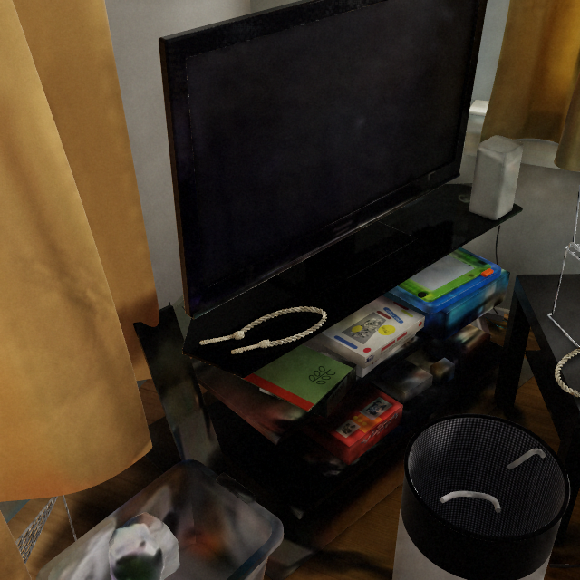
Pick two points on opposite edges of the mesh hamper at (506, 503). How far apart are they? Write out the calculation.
Physical size ≈ 30.4 cm
Endpoints: (402, 493), (566, 509)
Size in the image = √((566 - 402)² + (509 - 493)²) = 165 px
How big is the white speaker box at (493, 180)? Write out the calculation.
Physical size ≈ 23.5 cm
Endpoints: (487, 218), (502, 136)
Size in the image = √((502 - 487)² + (218 - 136)²) = 83 px
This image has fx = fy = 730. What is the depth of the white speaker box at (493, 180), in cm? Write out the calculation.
Distance = focal length × physical size / size in the image = 730 × 23.5 / 83 = 206.7 cm
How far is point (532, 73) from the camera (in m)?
2.06
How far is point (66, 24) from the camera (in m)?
1.36
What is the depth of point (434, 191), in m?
2.28
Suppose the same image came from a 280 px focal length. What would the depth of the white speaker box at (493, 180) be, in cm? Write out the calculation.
Distance = focal length × physical size / size in the image = 280 × 23.5 / 83 = 79.3 cm
